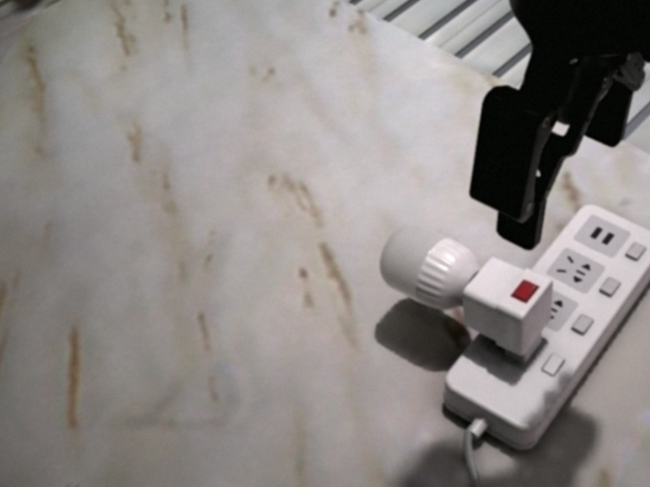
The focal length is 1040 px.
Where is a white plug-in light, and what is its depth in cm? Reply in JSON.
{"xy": [521, 316], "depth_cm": 66.5}
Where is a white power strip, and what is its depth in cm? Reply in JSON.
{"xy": [611, 245], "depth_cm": 78.7}
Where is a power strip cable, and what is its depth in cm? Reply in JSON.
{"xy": [467, 439], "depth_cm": 69.2}
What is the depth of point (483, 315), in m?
0.688
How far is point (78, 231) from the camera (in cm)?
83.2
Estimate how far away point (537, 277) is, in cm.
68.6
